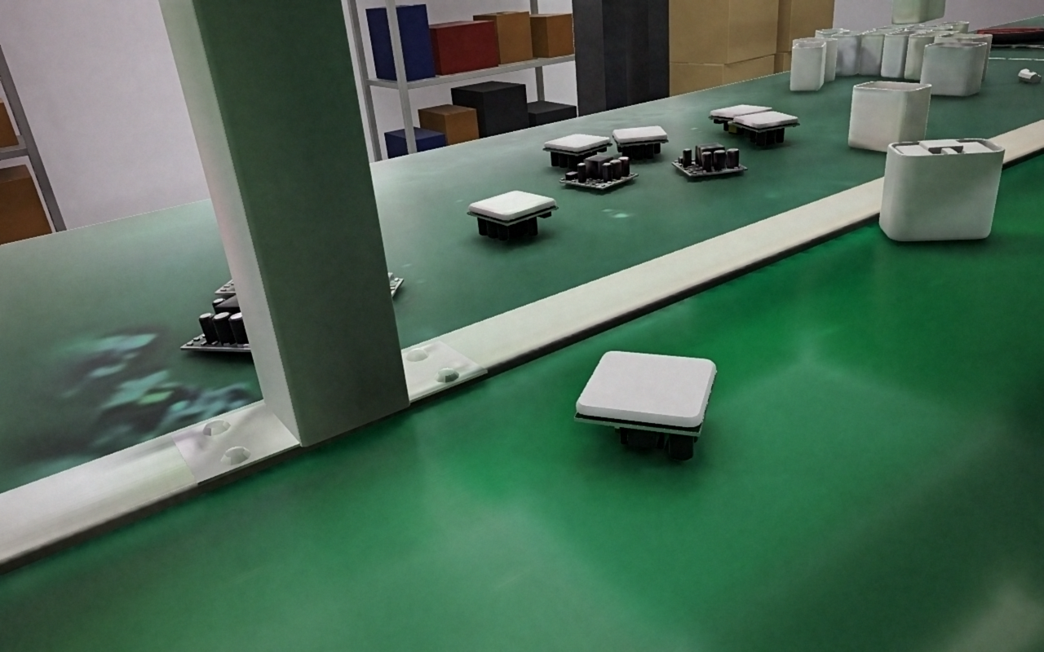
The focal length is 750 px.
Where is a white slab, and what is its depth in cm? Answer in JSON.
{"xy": [675, 385], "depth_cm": 22.3}
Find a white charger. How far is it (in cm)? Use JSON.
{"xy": [940, 178], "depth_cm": 34.7}
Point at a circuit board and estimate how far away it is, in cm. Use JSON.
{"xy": [727, 163], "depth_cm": 50.2}
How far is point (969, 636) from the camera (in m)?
0.159
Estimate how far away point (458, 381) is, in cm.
26.9
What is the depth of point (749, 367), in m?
0.269
